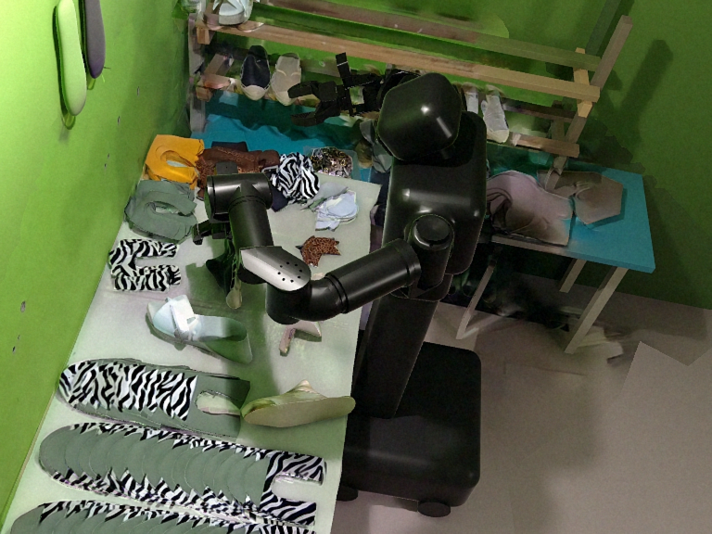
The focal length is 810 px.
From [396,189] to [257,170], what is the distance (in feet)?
2.15

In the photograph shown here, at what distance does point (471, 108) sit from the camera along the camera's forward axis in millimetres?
2301

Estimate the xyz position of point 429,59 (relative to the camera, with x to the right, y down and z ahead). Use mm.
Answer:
(196, -552, 2168)

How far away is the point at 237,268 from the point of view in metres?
1.51

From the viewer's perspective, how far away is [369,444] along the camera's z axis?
2307 millimetres

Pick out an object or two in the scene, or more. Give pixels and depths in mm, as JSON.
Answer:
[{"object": "white sandal", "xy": [163, 323], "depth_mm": 1814}, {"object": "wooden shoe rack", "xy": [563, 145], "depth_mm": 2337}, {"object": "zebra print cloth", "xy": [313, 186], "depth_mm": 2189}]

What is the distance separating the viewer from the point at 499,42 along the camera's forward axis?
7.465ft

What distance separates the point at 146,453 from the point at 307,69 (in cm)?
126.2

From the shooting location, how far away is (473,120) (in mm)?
1777

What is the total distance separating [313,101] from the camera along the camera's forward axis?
2.29 meters

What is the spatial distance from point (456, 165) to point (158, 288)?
0.77 meters

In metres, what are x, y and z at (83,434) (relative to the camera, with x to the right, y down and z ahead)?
(-0.557, 0.343, 1.667)

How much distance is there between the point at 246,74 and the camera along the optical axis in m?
2.25

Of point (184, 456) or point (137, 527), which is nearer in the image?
point (137, 527)

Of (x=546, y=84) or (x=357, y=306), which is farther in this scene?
(x=546, y=84)

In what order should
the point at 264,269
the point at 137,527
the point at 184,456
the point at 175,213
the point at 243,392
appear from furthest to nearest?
the point at 175,213 → the point at 243,392 → the point at 184,456 → the point at 137,527 → the point at 264,269

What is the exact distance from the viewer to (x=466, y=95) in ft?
7.62

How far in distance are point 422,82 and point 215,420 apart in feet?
2.70
